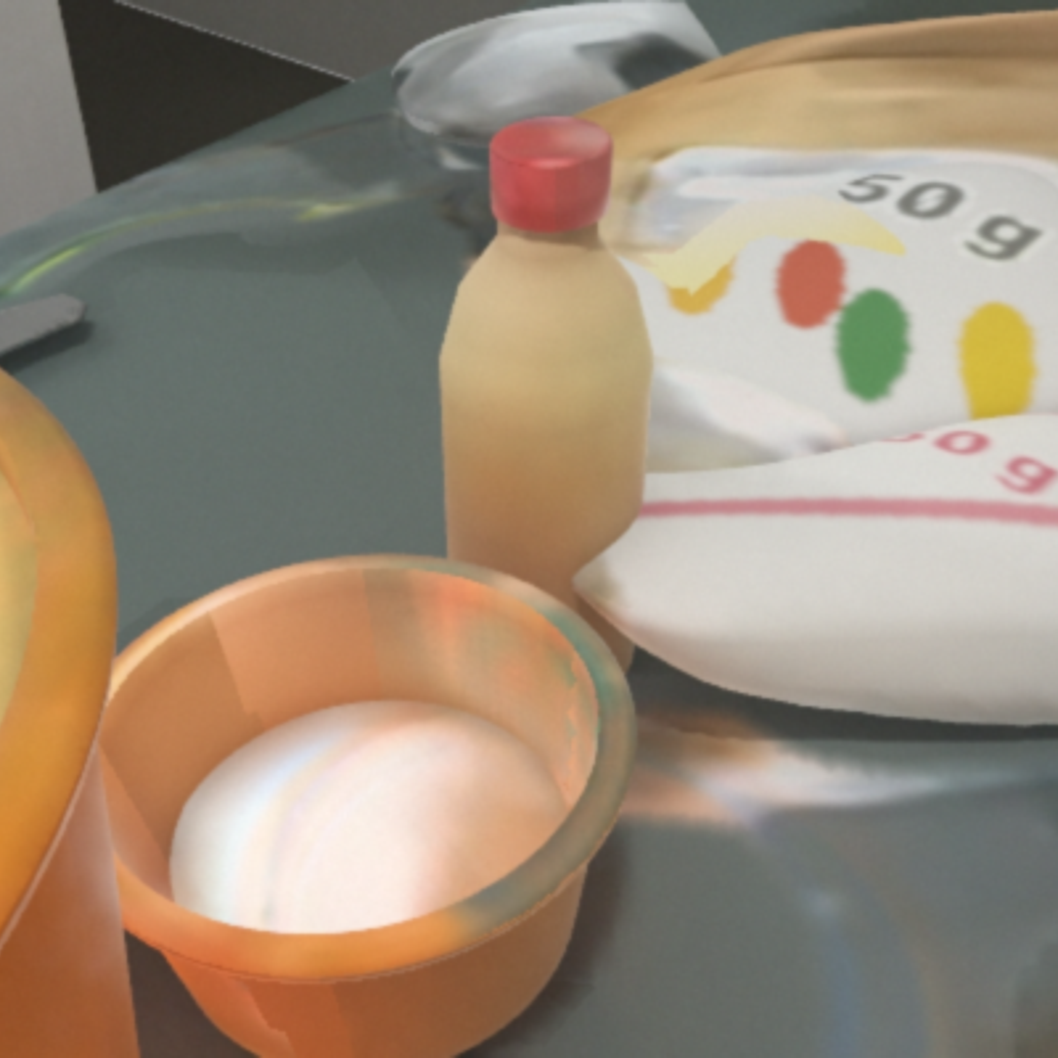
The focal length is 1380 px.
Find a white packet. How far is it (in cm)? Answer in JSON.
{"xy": [1056, 575], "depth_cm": 34.6}
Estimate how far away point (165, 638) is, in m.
0.330
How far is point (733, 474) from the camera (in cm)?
38.1
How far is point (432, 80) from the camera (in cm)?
67.2
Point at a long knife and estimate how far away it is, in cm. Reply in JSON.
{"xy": [25, 324], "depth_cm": 55.8}
